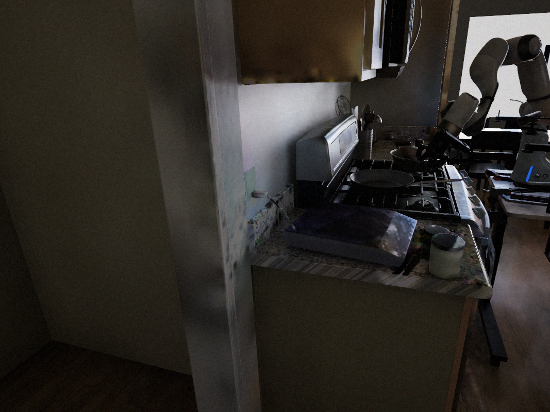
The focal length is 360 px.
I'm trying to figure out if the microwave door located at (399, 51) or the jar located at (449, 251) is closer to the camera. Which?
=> The jar
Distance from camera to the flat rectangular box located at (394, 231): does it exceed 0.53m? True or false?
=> True
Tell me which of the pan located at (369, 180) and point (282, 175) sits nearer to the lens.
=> Point (282, 175)
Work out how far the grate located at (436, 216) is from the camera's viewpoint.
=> Around 1.26m
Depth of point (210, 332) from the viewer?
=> Around 0.97m
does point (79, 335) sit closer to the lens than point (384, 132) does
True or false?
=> True
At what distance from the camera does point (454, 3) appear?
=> Around 2.26m
